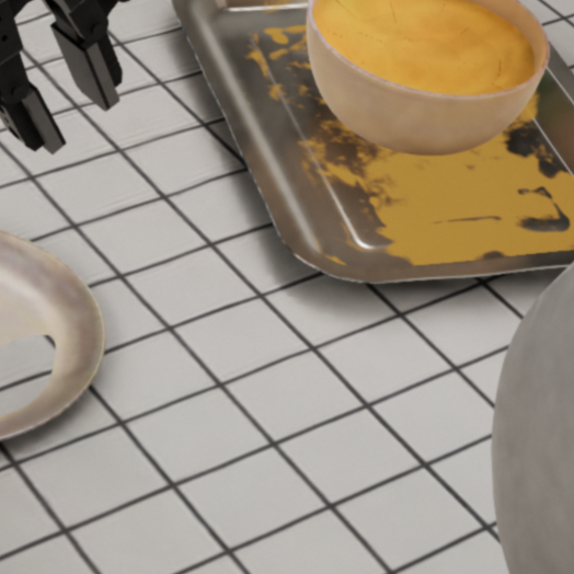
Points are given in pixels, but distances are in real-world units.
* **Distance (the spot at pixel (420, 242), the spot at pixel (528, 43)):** 5.0 inches.
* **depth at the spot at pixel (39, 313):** 31.5 inches.
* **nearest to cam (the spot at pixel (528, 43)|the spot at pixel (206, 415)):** The spot at pixel (206, 415).
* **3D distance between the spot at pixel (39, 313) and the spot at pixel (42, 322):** 0.2 inches.
